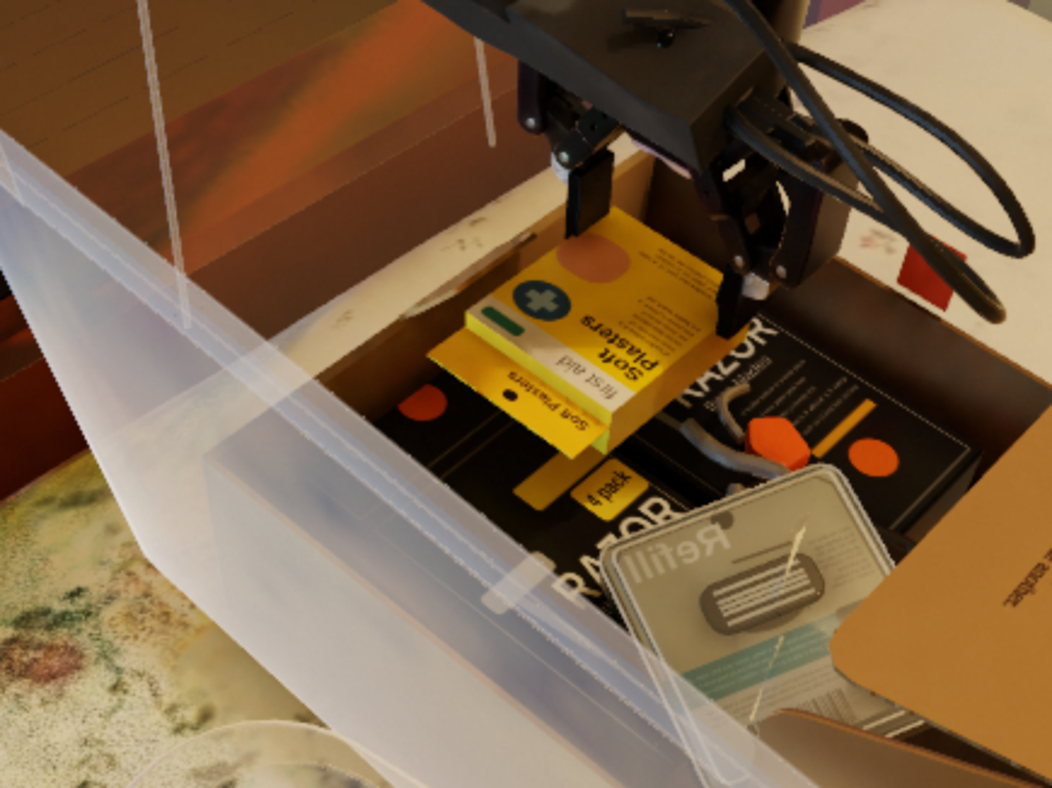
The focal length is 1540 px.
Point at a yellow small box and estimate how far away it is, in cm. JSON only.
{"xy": [586, 329], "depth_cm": 60.7}
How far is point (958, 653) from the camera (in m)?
0.402
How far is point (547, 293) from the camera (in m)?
0.618
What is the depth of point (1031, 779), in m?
0.628
